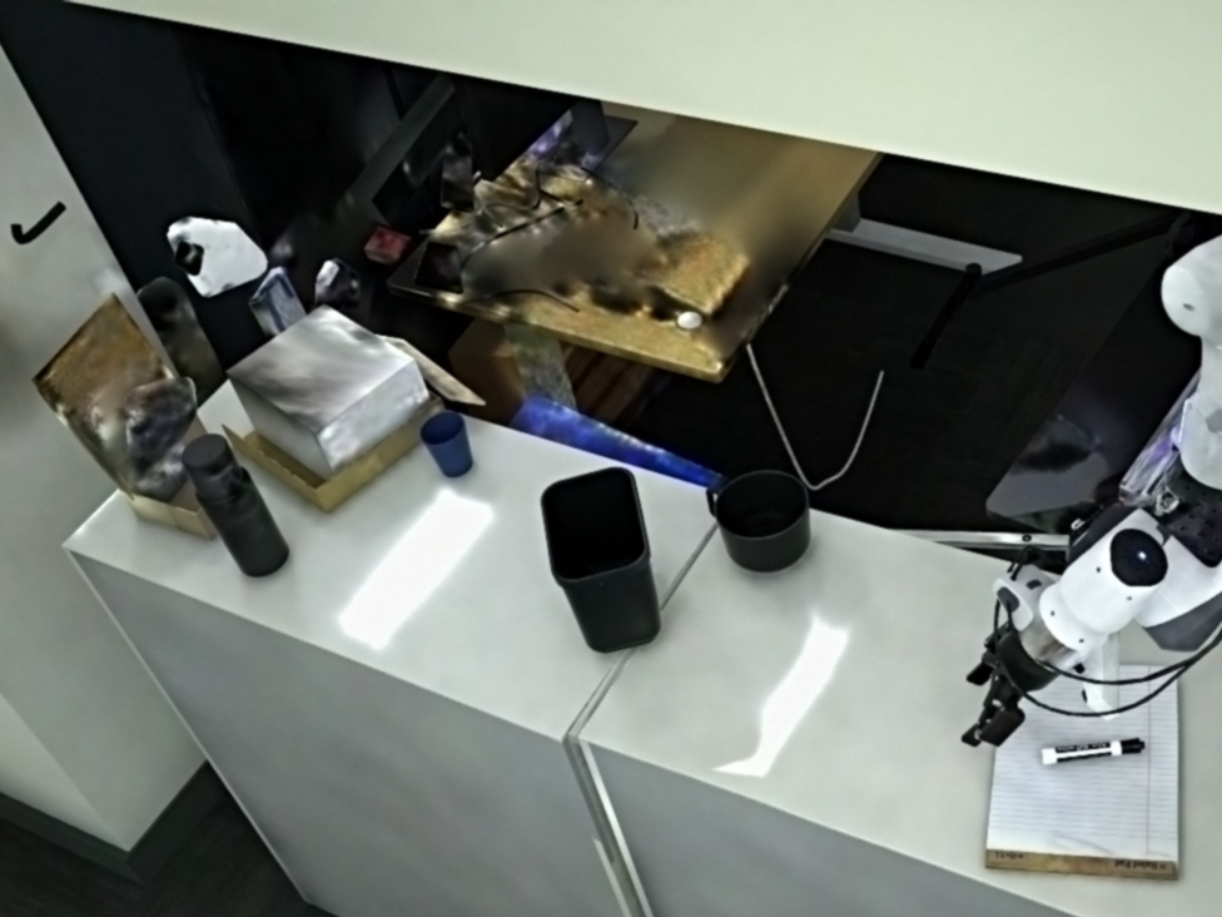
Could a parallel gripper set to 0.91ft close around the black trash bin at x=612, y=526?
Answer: yes
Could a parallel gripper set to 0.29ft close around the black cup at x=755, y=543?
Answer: no
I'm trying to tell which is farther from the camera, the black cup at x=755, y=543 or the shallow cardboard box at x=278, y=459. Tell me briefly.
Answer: The shallow cardboard box is further away.
